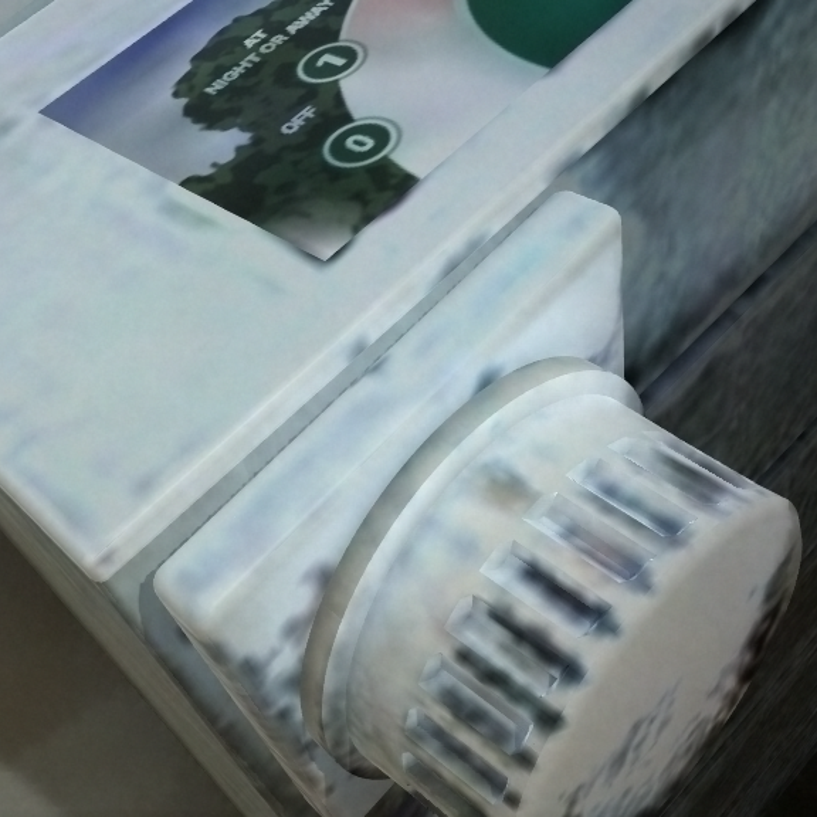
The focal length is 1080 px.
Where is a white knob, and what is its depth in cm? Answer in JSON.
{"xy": [538, 674], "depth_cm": 11.8}
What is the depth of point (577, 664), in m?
0.11
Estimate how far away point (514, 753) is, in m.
0.12
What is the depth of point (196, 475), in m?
0.12
